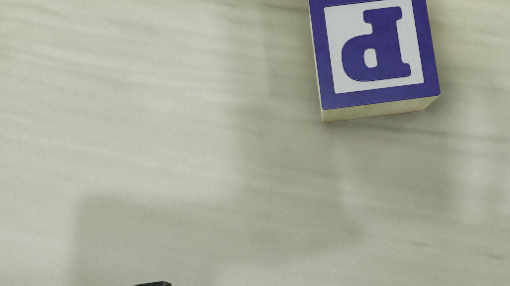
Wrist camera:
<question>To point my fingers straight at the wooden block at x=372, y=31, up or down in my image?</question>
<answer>up</answer>
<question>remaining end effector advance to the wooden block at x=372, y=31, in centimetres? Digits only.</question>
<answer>7.3</answer>
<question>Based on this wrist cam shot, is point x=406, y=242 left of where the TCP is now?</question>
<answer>No</answer>
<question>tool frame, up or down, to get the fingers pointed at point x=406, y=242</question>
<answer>down</answer>
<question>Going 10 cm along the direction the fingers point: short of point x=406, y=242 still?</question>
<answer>No</answer>
